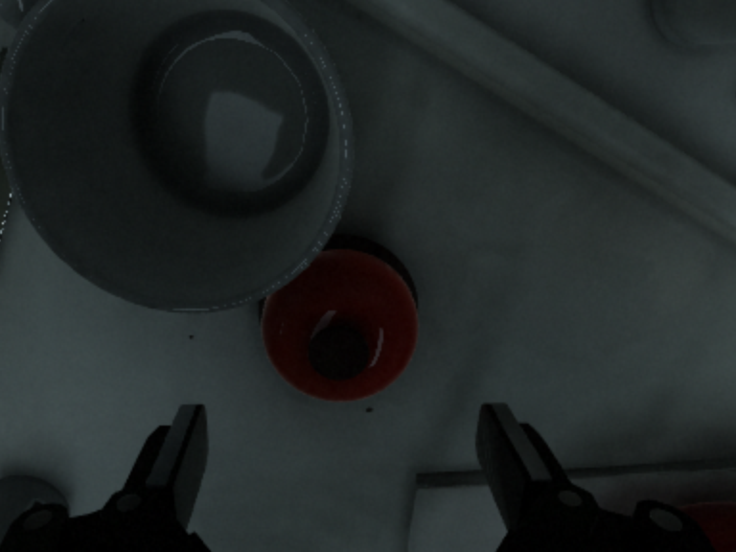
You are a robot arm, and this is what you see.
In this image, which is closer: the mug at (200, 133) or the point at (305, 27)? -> point at (305, 27)
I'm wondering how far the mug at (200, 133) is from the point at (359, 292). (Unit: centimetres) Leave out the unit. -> 8.5
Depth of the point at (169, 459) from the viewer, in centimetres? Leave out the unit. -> 13.4
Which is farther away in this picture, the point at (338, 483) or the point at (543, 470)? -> point at (338, 483)
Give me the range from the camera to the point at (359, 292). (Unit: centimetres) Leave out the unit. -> 20.2
